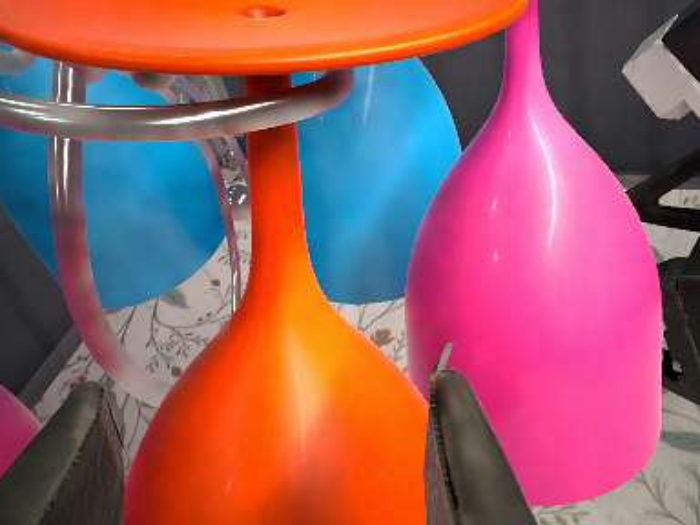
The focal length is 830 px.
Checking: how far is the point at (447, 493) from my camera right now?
83 mm
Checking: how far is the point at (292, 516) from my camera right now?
137 mm
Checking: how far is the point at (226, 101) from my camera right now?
95 mm
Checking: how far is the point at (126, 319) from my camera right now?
616 mm
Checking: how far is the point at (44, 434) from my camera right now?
94 mm
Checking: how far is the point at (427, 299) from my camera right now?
236 mm
